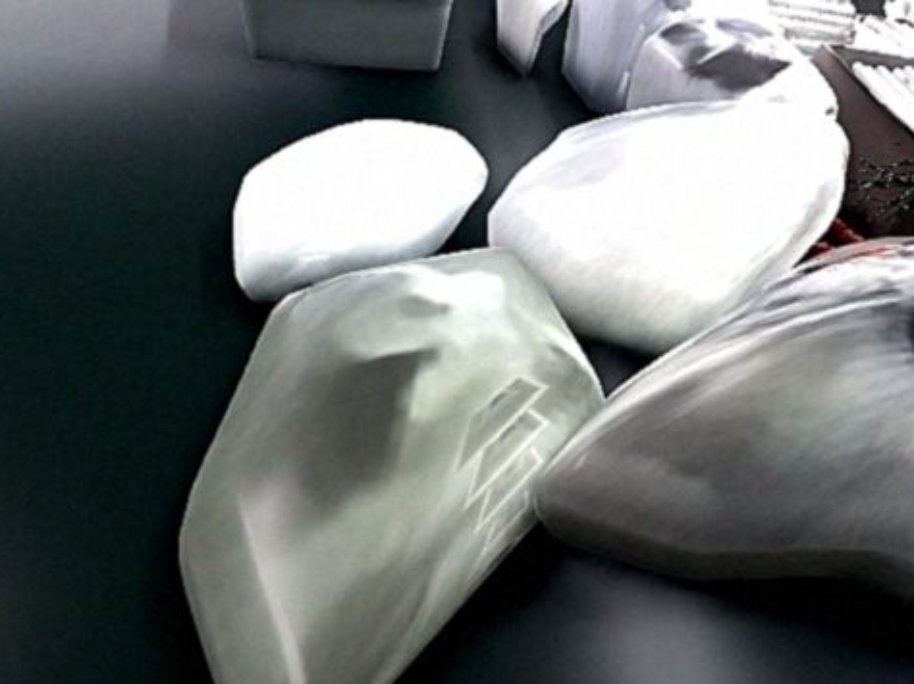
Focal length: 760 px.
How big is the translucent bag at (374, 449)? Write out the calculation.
Real size: about 27.5 cm
Opposite edges: (202, 643), (532, 273)
Size in pixels = sqrt((532 - 202)^2 + (643 - 273)^2) = 496 px
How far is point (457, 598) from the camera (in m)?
0.373
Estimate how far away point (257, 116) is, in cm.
67.0
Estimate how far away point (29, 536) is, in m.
0.384
